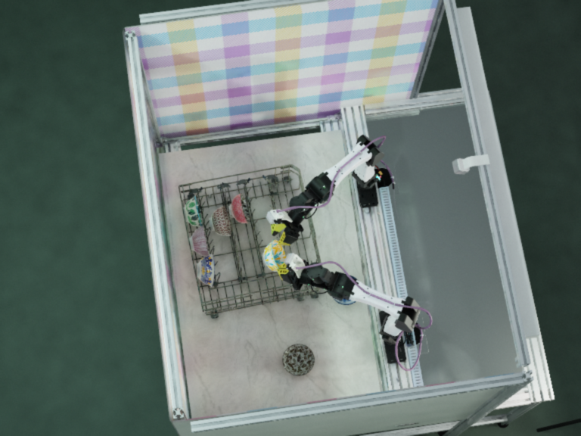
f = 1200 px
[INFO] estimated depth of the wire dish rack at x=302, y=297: 14.7 ft
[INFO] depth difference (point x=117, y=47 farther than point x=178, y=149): 3.0 ft
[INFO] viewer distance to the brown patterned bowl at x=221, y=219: 14.5 ft
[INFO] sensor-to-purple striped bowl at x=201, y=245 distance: 14.4 ft
